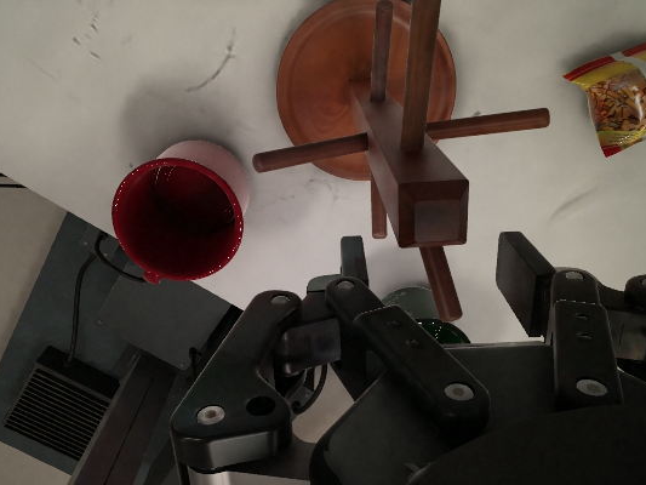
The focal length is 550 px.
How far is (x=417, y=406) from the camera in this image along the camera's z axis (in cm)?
11.3

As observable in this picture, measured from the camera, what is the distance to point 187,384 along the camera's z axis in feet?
3.717

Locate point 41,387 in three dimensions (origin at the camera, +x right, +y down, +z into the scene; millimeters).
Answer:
(-535, 275, 1051)

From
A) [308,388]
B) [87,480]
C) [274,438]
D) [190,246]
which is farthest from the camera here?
[308,388]

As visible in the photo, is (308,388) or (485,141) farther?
(308,388)

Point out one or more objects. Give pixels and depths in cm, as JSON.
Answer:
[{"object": "red mug", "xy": [187, 205], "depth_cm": 50.6}, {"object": "brown wooden mug tree", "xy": [393, 55], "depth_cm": 44.2}]

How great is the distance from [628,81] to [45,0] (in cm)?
46.3

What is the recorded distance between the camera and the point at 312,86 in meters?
0.452

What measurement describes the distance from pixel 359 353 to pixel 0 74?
462 millimetres

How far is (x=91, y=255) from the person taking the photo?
992 millimetres

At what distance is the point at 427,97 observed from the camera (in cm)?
19.8

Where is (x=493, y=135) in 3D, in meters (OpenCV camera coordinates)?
(0.150, -0.094, 0.485)

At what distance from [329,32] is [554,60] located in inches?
7.49

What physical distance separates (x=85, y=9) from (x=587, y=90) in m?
0.410

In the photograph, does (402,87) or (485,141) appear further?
(485,141)

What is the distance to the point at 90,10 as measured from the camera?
445 millimetres

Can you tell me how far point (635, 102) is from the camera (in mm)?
425

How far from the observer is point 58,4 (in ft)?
1.456
